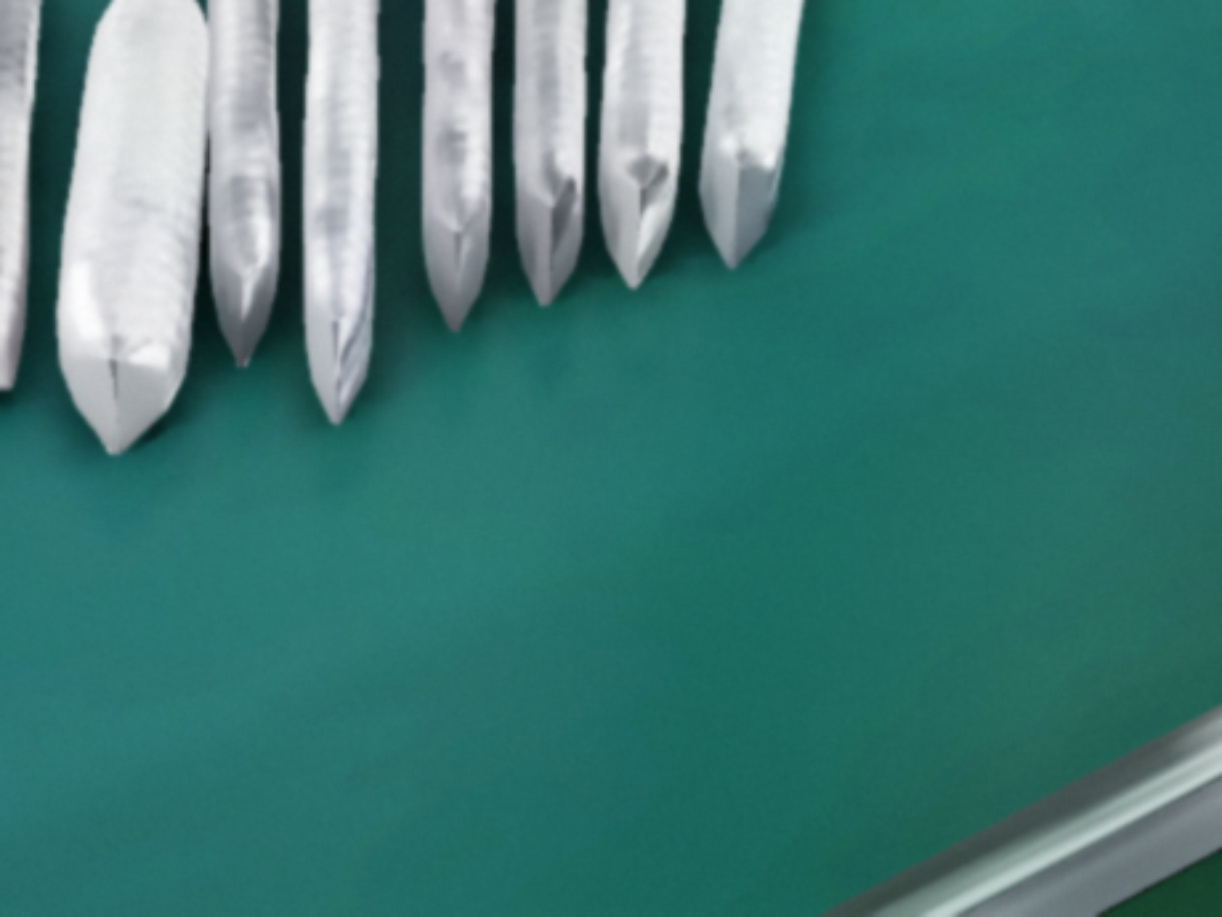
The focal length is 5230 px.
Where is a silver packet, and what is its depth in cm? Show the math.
Position in the image: (346, 235)
Opposite edges: (305, 137), (376, 139)
Size in pixels = √((376 - 305)² + (139 - 137)²) = 71 px
True size ≈ 1.1 cm
Distance from the camera = focal length · true size / size in pixels = 5230 · 1.1 / 71 = 81.0 cm
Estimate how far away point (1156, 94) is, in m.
0.883
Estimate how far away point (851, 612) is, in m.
0.809
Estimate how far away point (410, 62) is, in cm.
87.7
